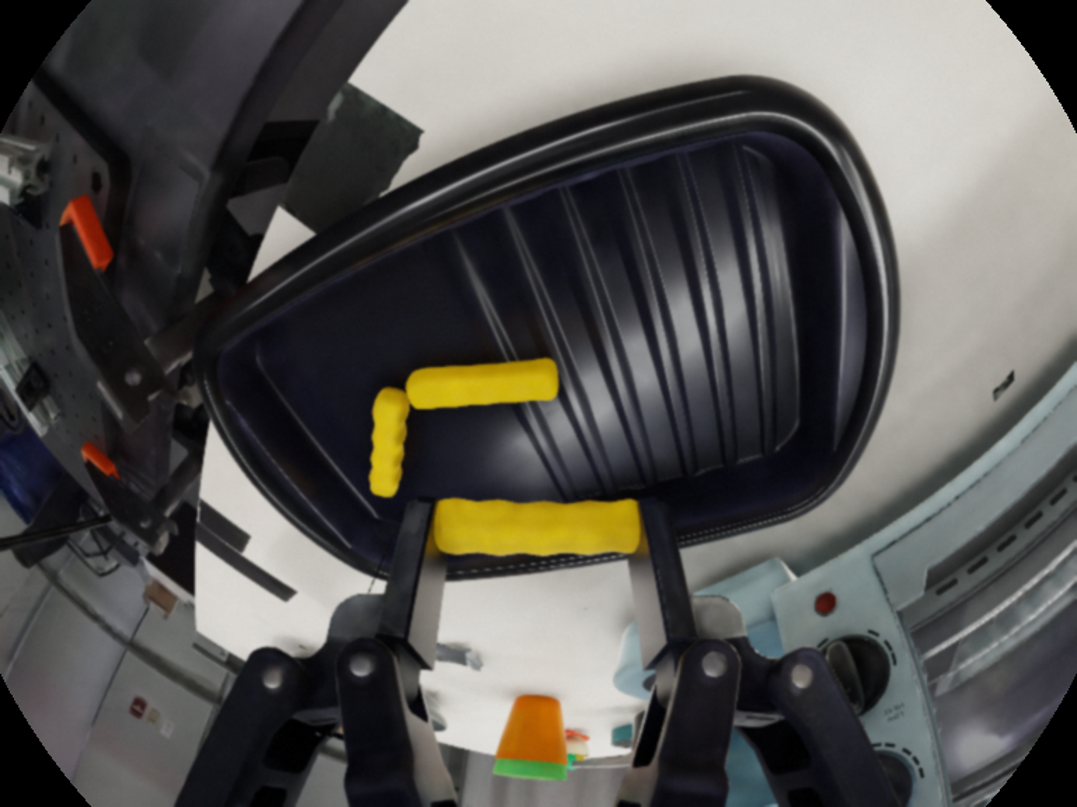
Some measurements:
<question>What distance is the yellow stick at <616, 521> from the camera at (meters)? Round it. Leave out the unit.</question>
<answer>0.09</answer>
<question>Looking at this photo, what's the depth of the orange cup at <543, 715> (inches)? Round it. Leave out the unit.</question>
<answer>14</answer>
